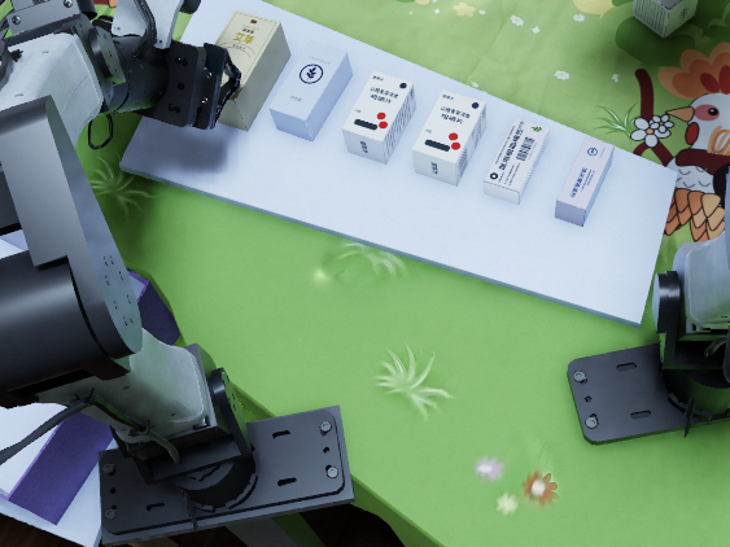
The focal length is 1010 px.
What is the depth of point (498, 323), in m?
0.843
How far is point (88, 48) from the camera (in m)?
0.648
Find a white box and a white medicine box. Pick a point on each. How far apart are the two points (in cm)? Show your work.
White box: at (455, 149), depth ≈ 86.2 cm
White medicine box: at (377, 112), depth ≈ 89.3 cm
Offset across the image ≈ 7.5 cm
Depth offset = 89.3 - 86.2 = 3.1 cm
Total distance = √(offset across the image² + depth offset²) = √(7.5² + 3.1²) = 8.1 cm
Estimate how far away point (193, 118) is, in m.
0.818
